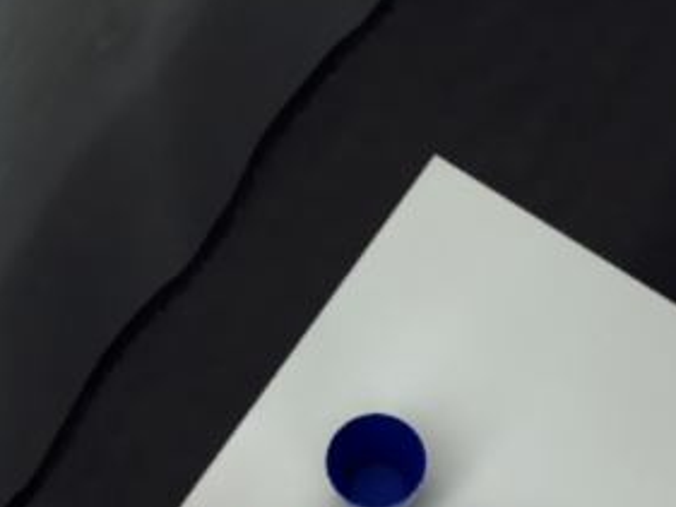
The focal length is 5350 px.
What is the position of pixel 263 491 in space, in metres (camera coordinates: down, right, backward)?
(0.187, -0.059, -4.207)

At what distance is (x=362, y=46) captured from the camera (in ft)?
16.93

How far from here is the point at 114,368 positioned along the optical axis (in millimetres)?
5056

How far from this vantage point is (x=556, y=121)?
512.8cm

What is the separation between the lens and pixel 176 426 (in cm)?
503.5

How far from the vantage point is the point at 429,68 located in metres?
5.15

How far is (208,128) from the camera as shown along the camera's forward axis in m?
4.82

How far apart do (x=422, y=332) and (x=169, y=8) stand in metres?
0.42

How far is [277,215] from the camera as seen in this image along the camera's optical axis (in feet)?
16.75

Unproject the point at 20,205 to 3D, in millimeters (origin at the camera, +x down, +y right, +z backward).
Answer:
(-40, -264, -4448)

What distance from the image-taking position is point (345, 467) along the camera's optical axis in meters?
4.19

